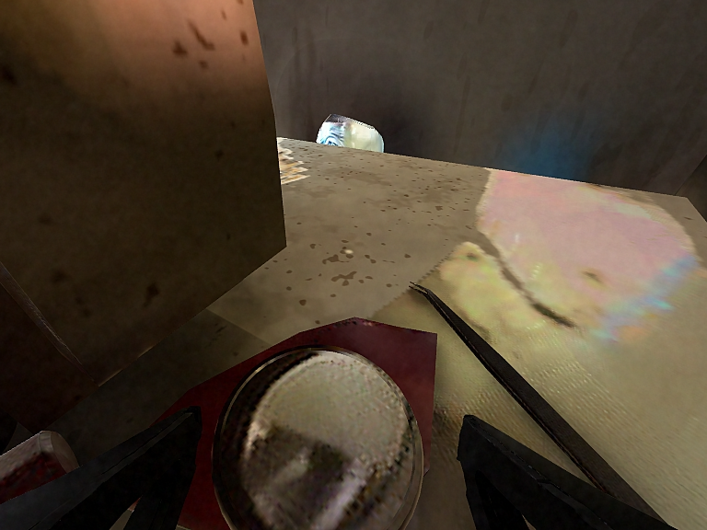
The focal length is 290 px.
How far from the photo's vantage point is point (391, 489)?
0.242 ft

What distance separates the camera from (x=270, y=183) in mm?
109

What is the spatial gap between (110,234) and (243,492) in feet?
0.234

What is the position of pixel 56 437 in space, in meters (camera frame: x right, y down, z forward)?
(-0.099, 0.057, 0.081)

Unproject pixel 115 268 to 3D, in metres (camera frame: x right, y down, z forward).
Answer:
(-0.061, 0.001, 0.064)

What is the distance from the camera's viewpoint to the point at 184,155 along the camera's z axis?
0.073m

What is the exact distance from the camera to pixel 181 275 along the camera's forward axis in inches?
3.27

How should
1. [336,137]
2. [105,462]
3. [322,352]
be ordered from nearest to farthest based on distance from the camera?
[105,462] < [322,352] < [336,137]

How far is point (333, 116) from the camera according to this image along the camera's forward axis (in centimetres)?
102.2

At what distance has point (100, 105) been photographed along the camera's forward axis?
54 millimetres

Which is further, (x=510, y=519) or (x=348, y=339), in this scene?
(x=348, y=339)

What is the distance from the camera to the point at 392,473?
77 mm

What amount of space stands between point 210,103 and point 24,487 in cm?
12.1

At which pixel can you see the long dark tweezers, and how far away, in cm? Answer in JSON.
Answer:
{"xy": [550, 418], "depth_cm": 12.3}

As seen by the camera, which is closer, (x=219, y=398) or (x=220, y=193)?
(x=220, y=193)

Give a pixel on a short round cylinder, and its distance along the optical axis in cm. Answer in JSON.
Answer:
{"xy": [322, 419], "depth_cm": 8.5}

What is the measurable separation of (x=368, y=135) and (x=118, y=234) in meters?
1.052

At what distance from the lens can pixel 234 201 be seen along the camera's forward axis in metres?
0.095

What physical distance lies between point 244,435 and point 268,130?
10.0 centimetres
